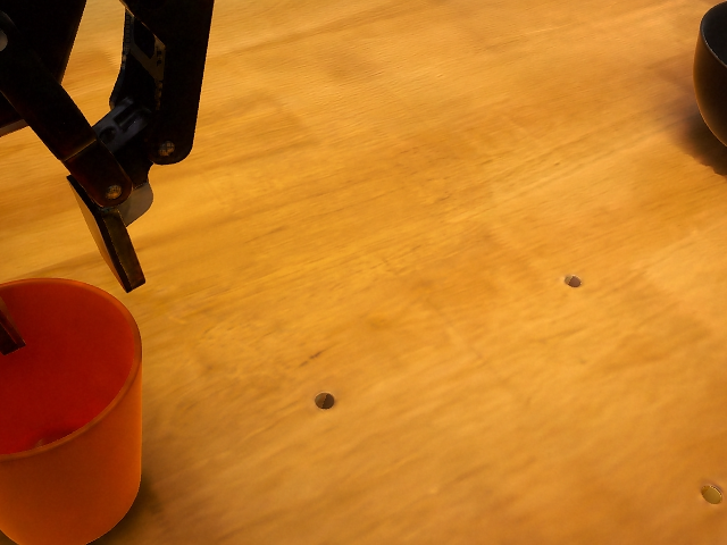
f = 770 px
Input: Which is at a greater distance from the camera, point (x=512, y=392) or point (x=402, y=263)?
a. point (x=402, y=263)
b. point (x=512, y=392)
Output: a
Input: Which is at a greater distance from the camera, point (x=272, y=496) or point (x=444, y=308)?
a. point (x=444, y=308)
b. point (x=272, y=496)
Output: a
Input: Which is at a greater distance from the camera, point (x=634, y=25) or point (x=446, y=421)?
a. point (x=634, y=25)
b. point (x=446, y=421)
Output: a
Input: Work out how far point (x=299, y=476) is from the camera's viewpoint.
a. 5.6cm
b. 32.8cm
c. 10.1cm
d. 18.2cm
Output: b
